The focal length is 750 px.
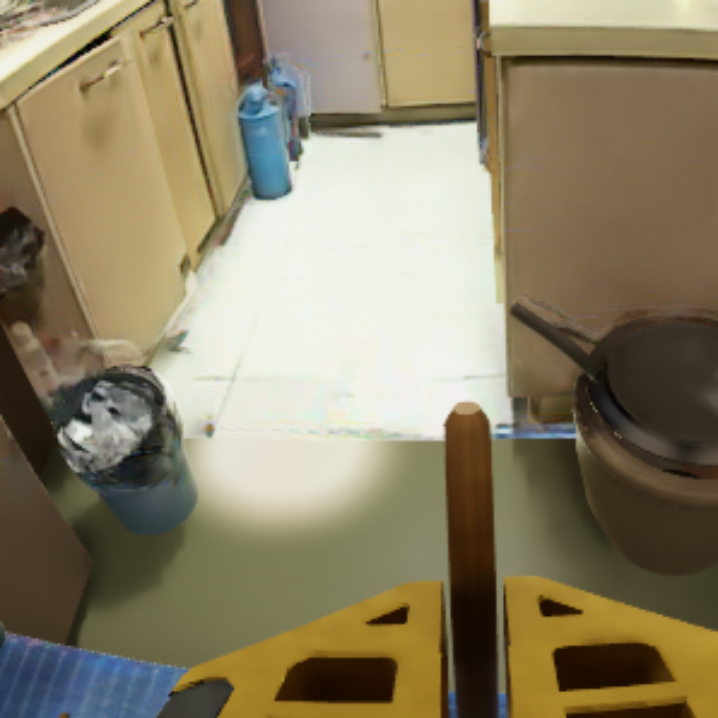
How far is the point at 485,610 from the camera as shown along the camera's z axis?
0.088m

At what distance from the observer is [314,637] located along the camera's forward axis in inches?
2.97

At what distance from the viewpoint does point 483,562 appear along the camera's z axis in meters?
0.084

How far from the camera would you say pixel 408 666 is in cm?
6.8

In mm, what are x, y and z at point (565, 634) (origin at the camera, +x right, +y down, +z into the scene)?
(21, 28, 71)

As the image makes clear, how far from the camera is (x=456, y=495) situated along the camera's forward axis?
0.263 ft

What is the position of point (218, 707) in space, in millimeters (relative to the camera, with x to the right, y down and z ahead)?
(-13, 31, 62)

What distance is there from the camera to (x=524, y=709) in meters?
0.058

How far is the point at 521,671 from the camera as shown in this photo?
0.064m

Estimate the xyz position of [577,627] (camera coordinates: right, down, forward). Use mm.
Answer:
(22, 28, 72)

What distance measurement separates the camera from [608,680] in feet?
0.233

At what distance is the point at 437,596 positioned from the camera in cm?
8.4
